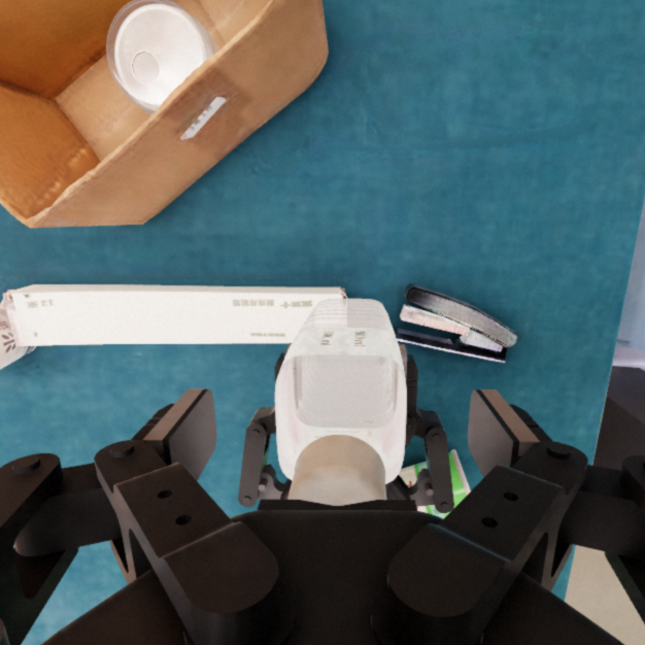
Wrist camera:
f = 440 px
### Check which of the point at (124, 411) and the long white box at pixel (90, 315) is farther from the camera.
The point at (124, 411).

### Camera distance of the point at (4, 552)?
7.9 cm.

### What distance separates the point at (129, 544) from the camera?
8.2 cm.

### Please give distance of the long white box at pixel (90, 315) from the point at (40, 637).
47.4 cm.

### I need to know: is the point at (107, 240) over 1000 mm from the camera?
No.

